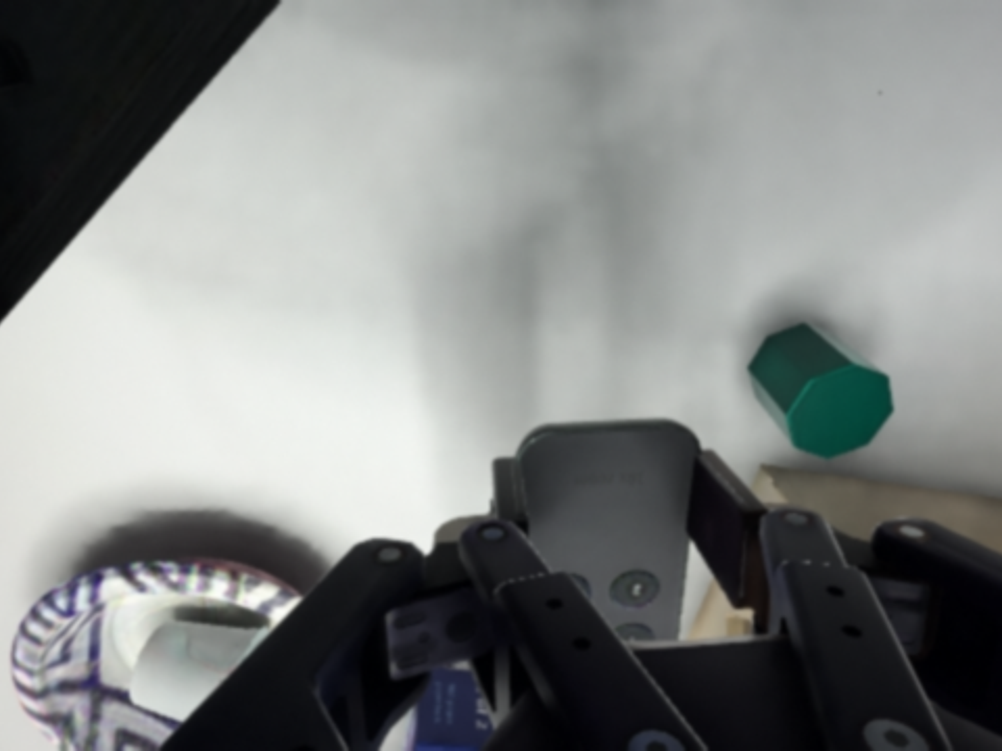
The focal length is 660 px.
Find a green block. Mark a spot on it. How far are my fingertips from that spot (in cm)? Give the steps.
Where the fingertips would meet: pixel (600, 484), depth ≈ 17.0 cm
Green block: pixel (829, 378), depth ≈ 23.4 cm
Forward = object depth - fingertip depth = 23.4 - 17.0 = 6.4 cm
Right of the fingertips ≈ 9.0 cm
Down from the fingertips ≈ -2.7 cm
Straight-line distance = √(forward² + right² + down²) = √(6.4² + 9.0² + (-2.7)²) = 11.4 cm
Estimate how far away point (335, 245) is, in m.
0.245
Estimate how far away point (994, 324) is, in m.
0.272
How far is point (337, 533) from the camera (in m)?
0.304
